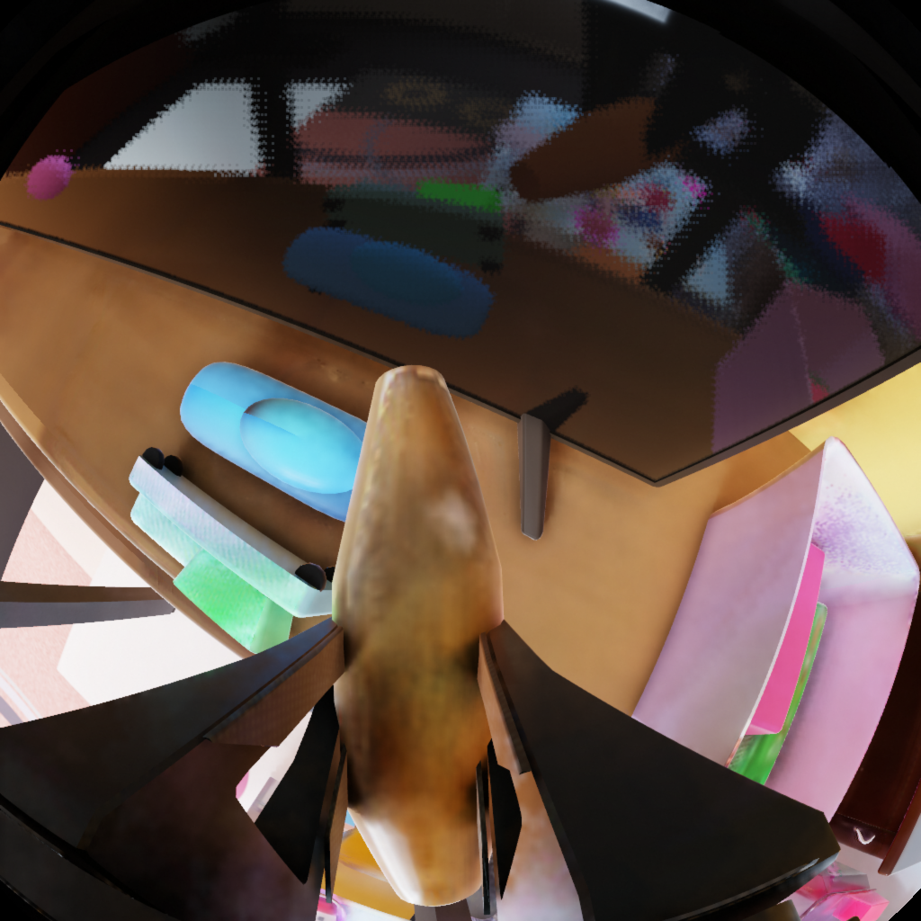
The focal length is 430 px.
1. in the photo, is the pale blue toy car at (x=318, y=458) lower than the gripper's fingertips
no
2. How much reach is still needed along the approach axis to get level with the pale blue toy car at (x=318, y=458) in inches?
about 4.0 inches
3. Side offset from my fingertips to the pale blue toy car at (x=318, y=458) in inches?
left: 2.1 inches
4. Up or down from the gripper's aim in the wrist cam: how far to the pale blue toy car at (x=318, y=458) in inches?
up: 0.6 inches
